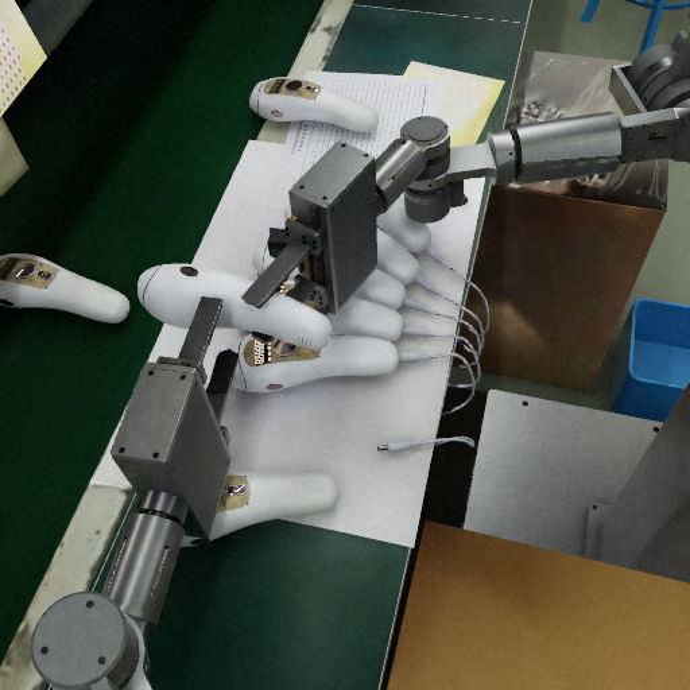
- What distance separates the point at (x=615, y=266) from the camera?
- Its depth is about 134.6 cm.
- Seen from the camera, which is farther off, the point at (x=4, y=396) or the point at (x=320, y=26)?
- It would be the point at (x=320, y=26).
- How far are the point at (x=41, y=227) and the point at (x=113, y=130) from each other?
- approx 20.9 cm
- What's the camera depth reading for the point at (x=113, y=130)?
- 114.6 cm, roughly.
